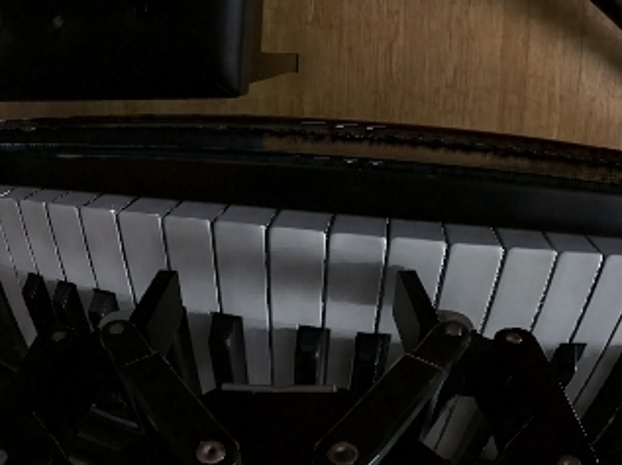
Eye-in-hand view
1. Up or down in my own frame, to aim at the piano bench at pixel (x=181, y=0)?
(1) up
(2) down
(1)
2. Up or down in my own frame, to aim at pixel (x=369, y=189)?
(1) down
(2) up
(2)
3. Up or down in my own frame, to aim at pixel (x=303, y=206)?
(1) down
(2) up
(2)
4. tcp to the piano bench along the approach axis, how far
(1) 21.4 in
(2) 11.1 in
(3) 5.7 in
(2)
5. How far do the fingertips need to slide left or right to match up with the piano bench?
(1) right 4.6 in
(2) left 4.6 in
(2)
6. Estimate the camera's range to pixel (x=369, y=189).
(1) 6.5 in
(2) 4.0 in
(1)
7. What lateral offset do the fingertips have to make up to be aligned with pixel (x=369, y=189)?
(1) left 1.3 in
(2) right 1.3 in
(2)
